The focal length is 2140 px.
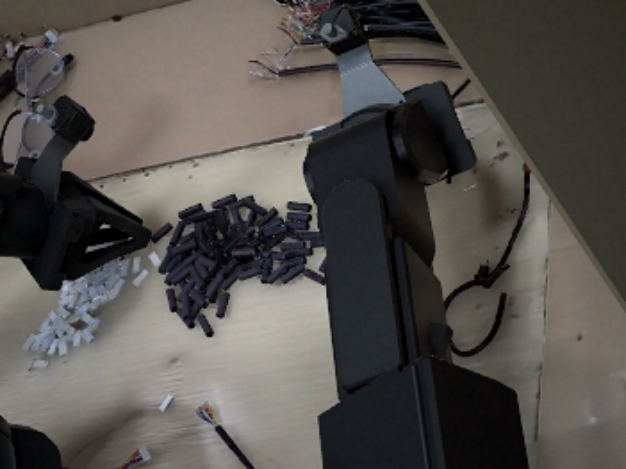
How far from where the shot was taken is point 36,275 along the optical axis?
163.4 cm

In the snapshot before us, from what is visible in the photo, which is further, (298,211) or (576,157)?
(298,211)

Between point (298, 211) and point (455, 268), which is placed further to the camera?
point (298, 211)

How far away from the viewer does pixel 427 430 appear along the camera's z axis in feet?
4.020

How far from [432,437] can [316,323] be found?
0.382 m

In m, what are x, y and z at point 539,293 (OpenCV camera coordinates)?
(0.160, 0.042, 1.512)

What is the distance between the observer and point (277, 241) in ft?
5.415

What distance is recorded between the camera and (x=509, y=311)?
59.67 inches

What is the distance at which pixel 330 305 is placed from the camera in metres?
1.335

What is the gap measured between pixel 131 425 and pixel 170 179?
0.233 meters

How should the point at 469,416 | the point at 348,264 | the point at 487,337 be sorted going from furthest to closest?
the point at 487,337
the point at 348,264
the point at 469,416

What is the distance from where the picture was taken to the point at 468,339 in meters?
1.518

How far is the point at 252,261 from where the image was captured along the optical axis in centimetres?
165.0

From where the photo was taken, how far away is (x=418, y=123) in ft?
4.695

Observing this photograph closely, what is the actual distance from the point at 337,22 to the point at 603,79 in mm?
398

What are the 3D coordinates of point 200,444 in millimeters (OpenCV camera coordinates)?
(-83, 156, 1578)

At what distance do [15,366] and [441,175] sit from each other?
45.0 cm
